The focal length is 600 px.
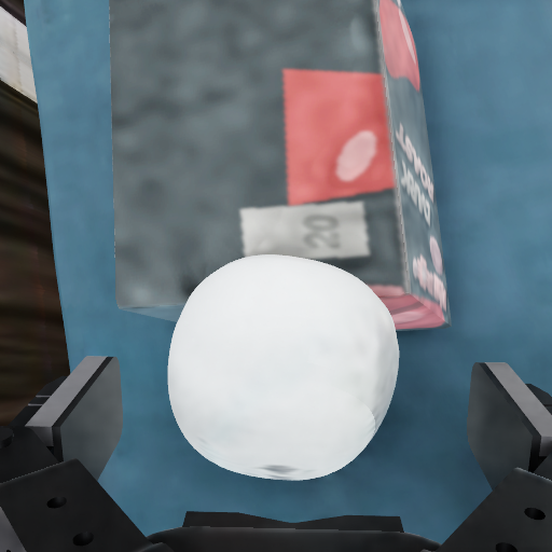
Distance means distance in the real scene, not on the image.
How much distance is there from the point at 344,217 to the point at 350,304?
1.22 inches

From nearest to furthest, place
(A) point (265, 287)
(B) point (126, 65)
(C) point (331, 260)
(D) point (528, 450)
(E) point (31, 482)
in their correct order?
(E) point (31, 482)
(D) point (528, 450)
(A) point (265, 287)
(C) point (331, 260)
(B) point (126, 65)

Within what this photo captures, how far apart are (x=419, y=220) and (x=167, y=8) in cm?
9.9

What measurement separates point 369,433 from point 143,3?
0.142 m

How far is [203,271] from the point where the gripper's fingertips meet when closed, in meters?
0.039

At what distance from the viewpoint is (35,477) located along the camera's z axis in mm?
84

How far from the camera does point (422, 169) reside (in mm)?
195

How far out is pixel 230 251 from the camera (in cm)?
16.2

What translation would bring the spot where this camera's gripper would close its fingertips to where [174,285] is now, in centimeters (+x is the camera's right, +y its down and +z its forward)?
(-3.2, -2.5, 1.2)

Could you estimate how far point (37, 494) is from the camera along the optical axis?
0.080 meters

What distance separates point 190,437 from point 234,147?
7.9 centimetres

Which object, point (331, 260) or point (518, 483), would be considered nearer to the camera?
point (518, 483)

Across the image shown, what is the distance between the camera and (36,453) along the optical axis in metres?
0.100

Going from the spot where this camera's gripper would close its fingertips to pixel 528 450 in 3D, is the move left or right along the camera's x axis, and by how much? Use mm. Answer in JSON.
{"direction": "right", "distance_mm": 41}

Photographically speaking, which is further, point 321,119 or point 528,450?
point 321,119

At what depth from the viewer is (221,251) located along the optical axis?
6.42 inches

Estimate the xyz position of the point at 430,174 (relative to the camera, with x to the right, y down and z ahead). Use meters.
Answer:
(0.055, -0.036, 0.214)

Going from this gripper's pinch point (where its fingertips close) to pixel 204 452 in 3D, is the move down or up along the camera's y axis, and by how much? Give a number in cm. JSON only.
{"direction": "down", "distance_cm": 2.0}

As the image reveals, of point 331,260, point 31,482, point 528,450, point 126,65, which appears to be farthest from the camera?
point 126,65

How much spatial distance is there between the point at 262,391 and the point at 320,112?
0.253 ft

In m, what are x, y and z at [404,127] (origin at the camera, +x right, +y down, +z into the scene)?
(0.037, -0.043, 0.176)

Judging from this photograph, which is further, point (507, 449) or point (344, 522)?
point (507, 449)

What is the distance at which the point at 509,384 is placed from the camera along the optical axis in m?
0.128

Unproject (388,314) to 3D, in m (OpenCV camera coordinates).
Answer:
(0.028, 0.009, 0.148)

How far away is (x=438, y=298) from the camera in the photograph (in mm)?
188

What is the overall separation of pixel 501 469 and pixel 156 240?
104 mm

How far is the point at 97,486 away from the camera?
82 millimetres
